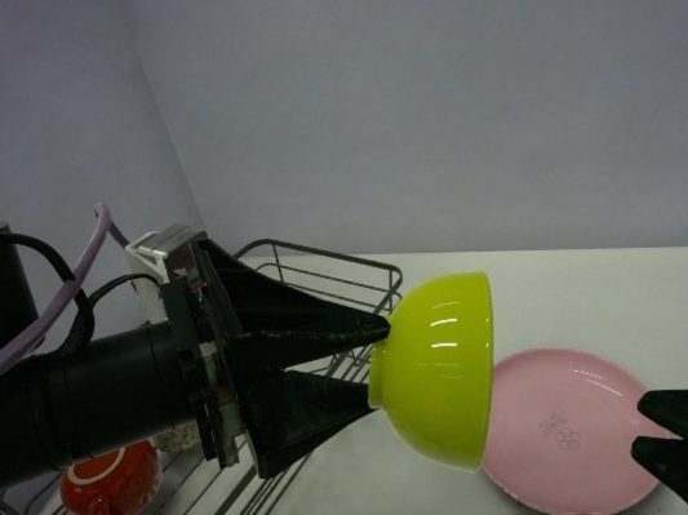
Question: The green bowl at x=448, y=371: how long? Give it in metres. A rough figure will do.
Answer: 0.09 meters.

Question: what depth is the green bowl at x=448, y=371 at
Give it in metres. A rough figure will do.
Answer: 0.23 meters.

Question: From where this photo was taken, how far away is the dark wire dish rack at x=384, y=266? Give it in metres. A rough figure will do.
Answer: 0.62 meters.

